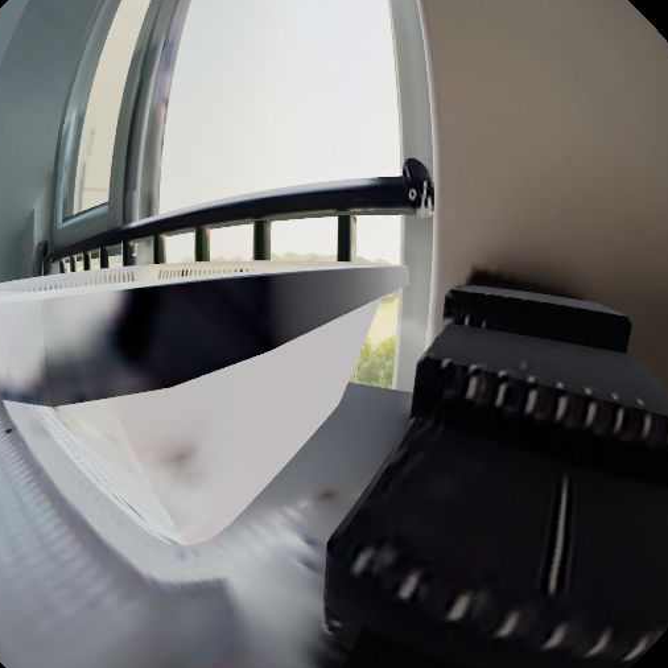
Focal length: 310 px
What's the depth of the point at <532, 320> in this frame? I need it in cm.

around 16.9 centimetres

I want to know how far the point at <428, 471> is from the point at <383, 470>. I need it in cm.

around 1.5 centimetres

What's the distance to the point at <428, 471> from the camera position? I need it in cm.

around 9.3 centimetres

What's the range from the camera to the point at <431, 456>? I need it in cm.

around 10.2 centimetres

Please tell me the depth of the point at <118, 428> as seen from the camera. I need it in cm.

around 5.9 centimetres

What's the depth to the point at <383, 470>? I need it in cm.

around 9.5 centimetres

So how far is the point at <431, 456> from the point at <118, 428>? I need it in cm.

around 9.7 centimetres

